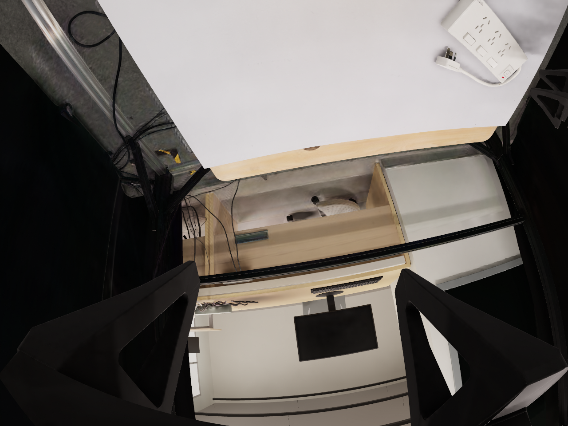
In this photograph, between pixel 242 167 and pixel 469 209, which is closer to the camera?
pixel 242 167

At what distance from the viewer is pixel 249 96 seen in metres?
0.444

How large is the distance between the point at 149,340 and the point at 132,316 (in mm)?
1475

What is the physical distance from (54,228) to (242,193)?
1278 millimetres

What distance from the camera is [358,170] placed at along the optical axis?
1.823 m

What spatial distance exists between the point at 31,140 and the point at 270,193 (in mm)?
1541

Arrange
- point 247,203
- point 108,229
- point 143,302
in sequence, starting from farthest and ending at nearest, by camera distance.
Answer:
point 247,203
point 108,229
point 143,302

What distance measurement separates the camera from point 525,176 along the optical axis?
50.39 inches

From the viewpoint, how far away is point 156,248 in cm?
132.3

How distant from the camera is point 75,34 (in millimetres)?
675

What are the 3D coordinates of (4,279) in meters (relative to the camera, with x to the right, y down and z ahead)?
(-0.933, 0.223, 0.554)

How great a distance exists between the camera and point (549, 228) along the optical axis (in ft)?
3.642

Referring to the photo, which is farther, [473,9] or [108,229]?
[108,229]

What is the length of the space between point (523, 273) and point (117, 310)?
1965 mm

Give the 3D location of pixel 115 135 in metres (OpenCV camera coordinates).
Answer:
(-0.888, -0.407, 1.216)

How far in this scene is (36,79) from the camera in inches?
30.17

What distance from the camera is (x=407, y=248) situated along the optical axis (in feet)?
3.804
